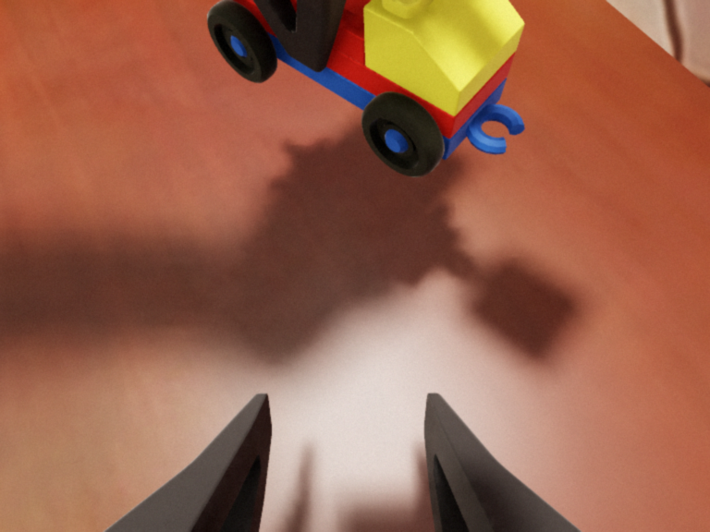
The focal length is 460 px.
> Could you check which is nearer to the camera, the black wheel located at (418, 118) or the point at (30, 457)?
The black wheel located at (418, 118)
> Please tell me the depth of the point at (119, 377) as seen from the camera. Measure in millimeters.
211 mm
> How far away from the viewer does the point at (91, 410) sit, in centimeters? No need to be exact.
21 cm
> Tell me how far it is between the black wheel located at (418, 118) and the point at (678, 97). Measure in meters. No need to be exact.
0.22 m
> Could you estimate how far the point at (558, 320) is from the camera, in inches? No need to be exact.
8 in
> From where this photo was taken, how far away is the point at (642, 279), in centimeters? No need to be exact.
22 cm
